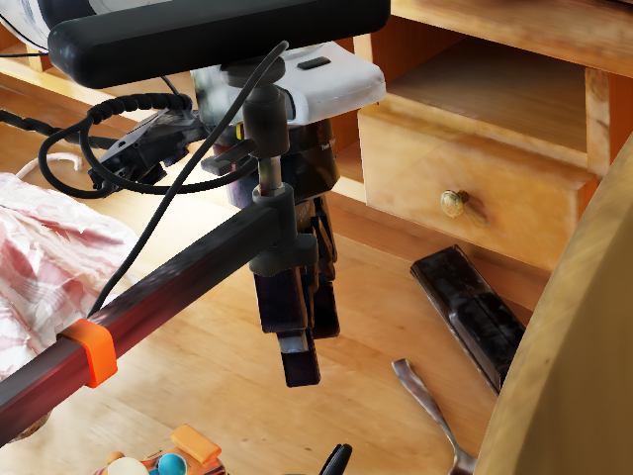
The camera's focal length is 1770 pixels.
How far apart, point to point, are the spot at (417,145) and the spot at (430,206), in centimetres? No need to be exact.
Close to 5 cm.
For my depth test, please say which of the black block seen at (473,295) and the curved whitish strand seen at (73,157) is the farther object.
It's the curved whitish strand.
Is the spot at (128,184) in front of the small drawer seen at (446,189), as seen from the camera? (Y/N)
Y
